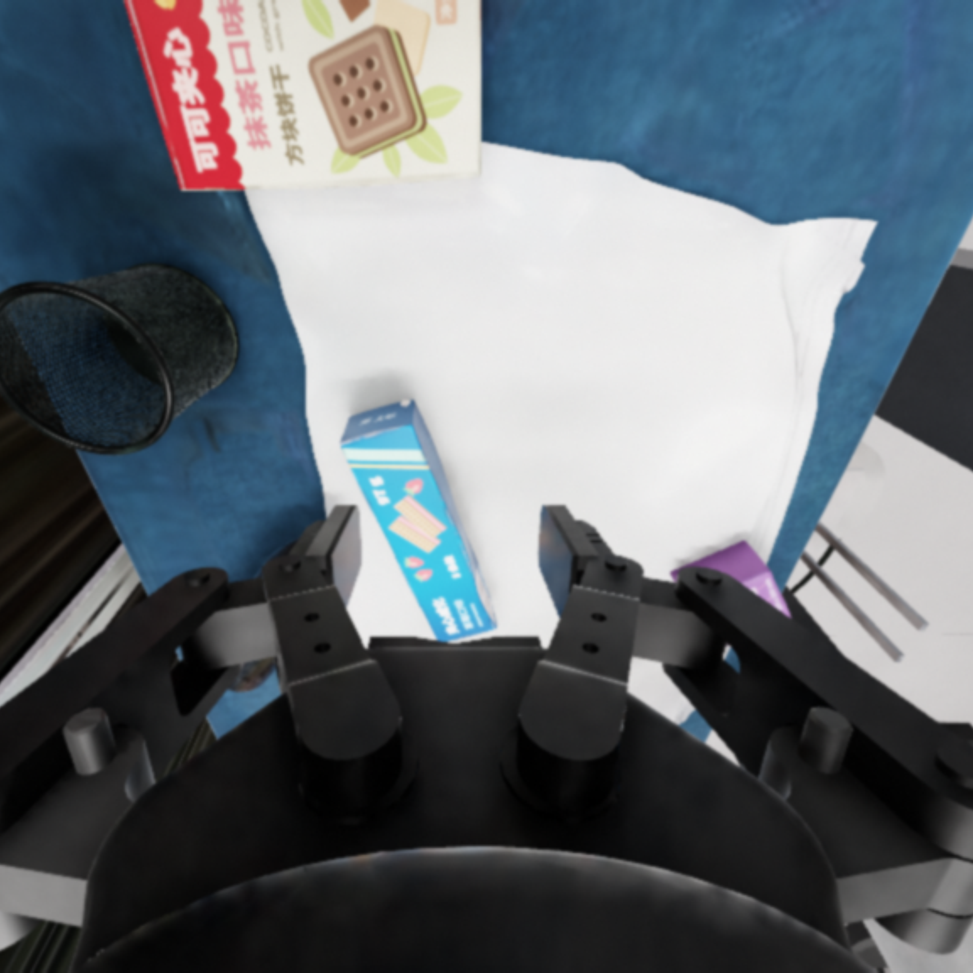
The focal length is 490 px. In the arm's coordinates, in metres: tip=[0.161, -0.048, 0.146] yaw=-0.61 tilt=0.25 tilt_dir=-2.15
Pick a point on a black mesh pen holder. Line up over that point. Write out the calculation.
Black mesh pen holder: at (130, 326)
Spot straight below the gripper: (444, 342)
Gap right in the image ≈ -0.148 m
Gap up in the image ≈ 0.034 m
Image right, in the arm's axes = (cos(yaw), sin(yaw)) = (cos(-0.61), sin(-0.61)) = (0.820, -0.573)
Image up, in the arm's axes = (-sin(yaw), cos(yaw)) = (0.573, 0.820)
Move = gap right * image right + gap up * image up = -0.148 * (0.820, -0.573) + 0.034 * (0.573, 0.820) = (-0.102, 0.113) m
Goal = tip + move = (0.161, -0.048) + (-0.102, 0.113) = (0.059, 0.065) m
Distance to move = sqrt((-0.102)^2 + 0.113^2) = 0.152 m
Already lined up (within 0.02 m)? 0.152 >= 0.02, so no
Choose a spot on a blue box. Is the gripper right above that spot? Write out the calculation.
Blue box: at (440, 566)
Spot straight below the gripper: (444, 342)
Gap right in the image ≈ -0.004 m
Gap up in the image ≈ -0.162 m
Image right, in the arm's axes = (cos(yaw), sin(yaw)) = (cos(-0.61), sin(-0.61)) = (0.820, -0.573)
Image up, in the arm's axes = (-sin(yaw), cos(yaw)) = (0.573, 0.820)
Move = gap right * image right + gap up * image up = -0.004 * (0.820, -0.573) + (-0.162) * (0.573, 0.820) = (-0.096, -0.131) m
Goal = tip + move = (0.161, -0.048) + (-0.096, -0.131) = (0.065, -0.179) m
Distance to move = sqrt((-0.096)^2 + (-0.131)^2) = 0.162 m
Lined up (within 0.02 m)? 0.162 >= 0.02, so no
